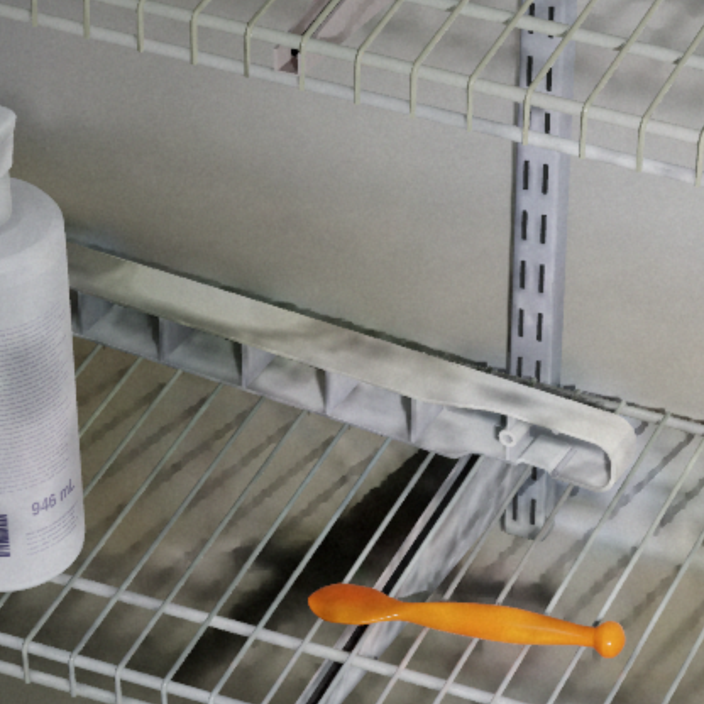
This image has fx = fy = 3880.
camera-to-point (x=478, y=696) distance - 1.87 meters
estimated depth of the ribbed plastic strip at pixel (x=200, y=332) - 2.10 meters
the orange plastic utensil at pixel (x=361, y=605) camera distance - 1.91 meters
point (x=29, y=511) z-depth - 1.90 meters
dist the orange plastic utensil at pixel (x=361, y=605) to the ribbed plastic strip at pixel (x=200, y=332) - 0.25 meters
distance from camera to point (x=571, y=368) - 2.09 meters
